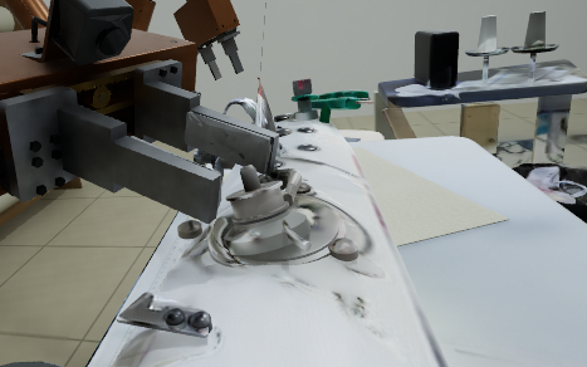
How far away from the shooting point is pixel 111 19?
0.407 feet

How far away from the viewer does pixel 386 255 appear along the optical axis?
136mm

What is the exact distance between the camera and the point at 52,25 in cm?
12.2

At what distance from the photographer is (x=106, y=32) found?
0.12 m

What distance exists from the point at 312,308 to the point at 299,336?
0.01 meters

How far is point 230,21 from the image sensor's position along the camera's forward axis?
0.65 metres

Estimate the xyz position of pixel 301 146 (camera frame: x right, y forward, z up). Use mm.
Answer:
(-1, 222, 24)

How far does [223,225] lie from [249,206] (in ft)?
0.07

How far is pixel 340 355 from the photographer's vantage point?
0.311ft

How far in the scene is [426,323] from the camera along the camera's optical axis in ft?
0.37

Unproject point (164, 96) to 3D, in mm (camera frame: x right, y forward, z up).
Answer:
(-58, 154, 39)

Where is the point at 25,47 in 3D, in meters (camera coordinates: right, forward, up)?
(-0.128, 0.148, 0.065)

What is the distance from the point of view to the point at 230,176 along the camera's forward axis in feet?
0.69

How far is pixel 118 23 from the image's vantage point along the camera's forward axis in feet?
0.42

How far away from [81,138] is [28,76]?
0.03 metres
